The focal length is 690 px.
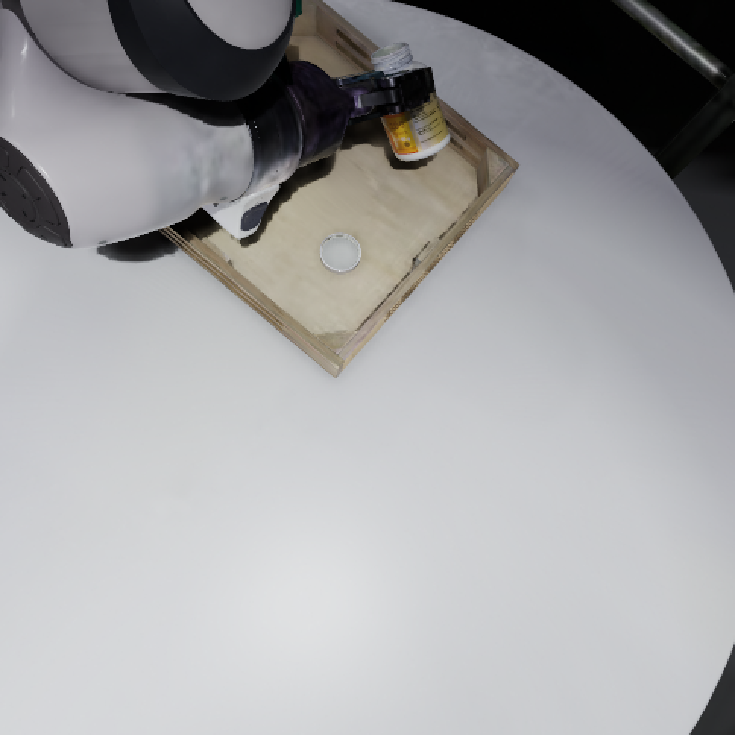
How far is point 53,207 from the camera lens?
37.6 centimetres

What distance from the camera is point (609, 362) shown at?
692 millimetres

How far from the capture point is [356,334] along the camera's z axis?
2.043 ft

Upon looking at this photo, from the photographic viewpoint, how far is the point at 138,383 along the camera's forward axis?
65.2cm

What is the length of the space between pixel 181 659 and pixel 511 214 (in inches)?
20.27

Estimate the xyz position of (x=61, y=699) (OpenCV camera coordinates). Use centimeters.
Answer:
(-23.3, 25.6, 60.0)

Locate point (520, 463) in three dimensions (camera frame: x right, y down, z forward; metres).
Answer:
(0.153, 0.091, 0.664)

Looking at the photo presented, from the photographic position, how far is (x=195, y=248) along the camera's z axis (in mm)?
626

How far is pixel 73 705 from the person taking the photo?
0.60 metres

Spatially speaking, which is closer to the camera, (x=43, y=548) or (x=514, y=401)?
(x=43, y=548)

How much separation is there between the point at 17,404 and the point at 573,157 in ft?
1.97

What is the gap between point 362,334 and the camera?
2.044 ft

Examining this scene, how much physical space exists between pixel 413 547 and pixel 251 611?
0.484 feet

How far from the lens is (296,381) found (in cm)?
66.3

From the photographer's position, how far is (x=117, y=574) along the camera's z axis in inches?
24.41

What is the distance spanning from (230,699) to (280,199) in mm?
448

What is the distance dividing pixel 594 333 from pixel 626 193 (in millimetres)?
173

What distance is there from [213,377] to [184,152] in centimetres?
28.3

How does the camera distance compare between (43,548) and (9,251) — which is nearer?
(43,548)

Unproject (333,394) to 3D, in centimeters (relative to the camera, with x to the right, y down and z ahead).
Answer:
(-2.7, 2.2, 66.3)
